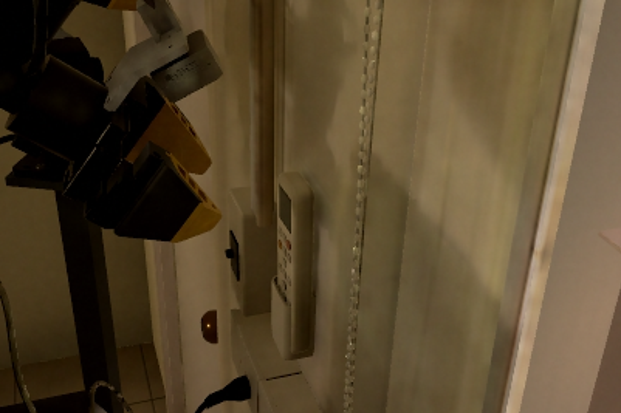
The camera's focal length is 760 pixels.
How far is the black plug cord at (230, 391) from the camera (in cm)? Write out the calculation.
Physical size ≈ 4.6 cm
Edges: (206, 400), (250, 385)
Apparent size = √((250 − 206)² + (400 − 385)²) = 46 px
Depth = focal length × physical size ÷ apparent size = 760 × 4.6 ÷ 46 = 76.0 cm
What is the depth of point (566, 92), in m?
0.282
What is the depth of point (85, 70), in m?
0.978
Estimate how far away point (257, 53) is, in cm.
65.7
